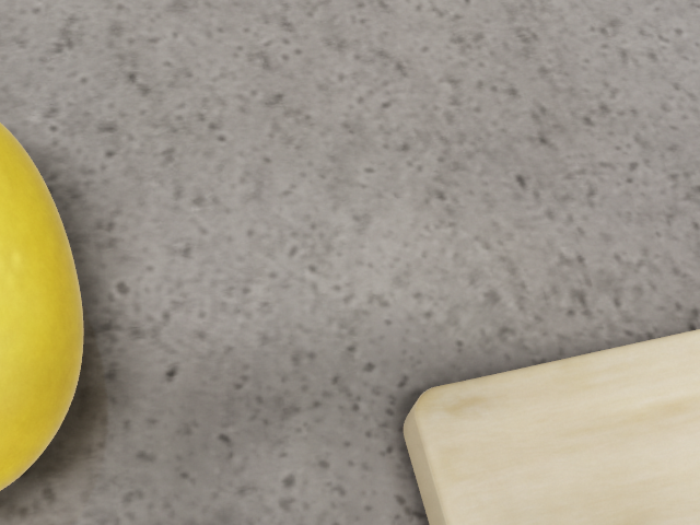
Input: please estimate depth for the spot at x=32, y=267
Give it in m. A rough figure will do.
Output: approx. 0.18 meters
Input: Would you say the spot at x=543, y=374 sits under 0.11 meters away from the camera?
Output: nope
